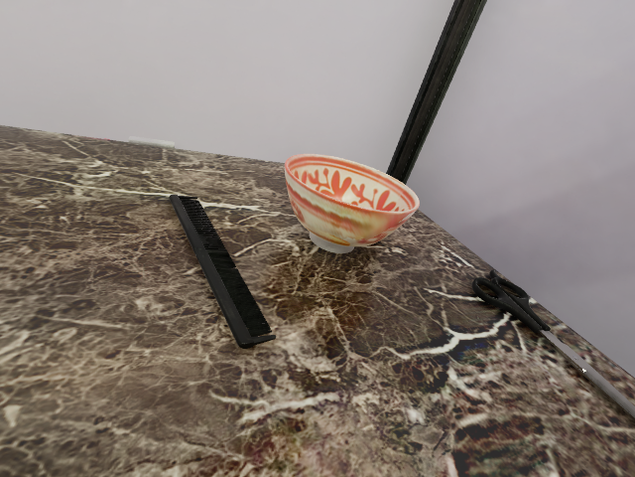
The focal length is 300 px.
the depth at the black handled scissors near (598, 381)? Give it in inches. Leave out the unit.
8.1
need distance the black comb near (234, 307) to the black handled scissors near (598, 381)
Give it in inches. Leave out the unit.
9.5
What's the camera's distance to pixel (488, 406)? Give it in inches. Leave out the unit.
6.6
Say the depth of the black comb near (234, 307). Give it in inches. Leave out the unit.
6.8
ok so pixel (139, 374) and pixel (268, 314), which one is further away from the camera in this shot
pixel (268, 314)
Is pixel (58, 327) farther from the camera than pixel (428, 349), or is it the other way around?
pixel (428, 349)
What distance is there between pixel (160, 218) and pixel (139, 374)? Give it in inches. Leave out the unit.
5.4
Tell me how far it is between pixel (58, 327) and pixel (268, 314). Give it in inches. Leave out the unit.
4.0
